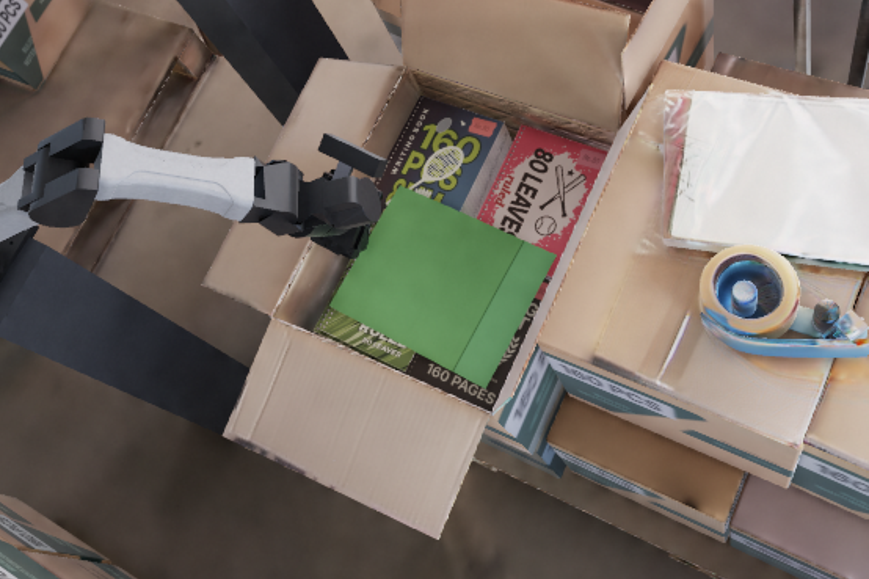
For my lab report, what is the width of the open cardboard box at [322, 436]? Report lengths in metres. Digits only. Answer: 0.17
Find the distance between the open cardboard box at [322, 436] and the stacked carton at [38, 537]. Report lengths in metres. Digits only. Answer: 0.78
How much distance separates the camera from the open cardboard box at [322, 436]? Report lengths in metres. Digits only. Answer: 1.35
Which is the closer of the two, the green notebook at [338, 322] or the stacked carton at [38, 537]? Answer: green notebook
